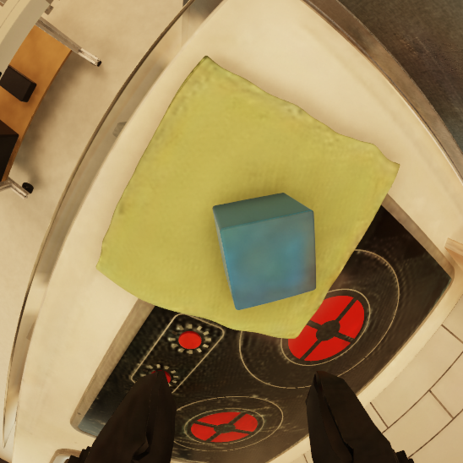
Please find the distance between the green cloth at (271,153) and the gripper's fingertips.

~0.091 meters.

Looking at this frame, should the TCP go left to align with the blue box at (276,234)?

No.

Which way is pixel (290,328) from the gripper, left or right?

Right.

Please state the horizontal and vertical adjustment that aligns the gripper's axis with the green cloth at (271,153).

Right: 0.012 meters, up: 0.078 meters.

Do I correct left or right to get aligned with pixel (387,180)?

Right.

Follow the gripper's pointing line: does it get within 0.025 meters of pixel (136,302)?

No.

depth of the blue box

~0.083 meters.

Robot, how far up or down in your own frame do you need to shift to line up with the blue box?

Up: 0.056 meters.

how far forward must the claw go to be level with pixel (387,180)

~0.057 meters.

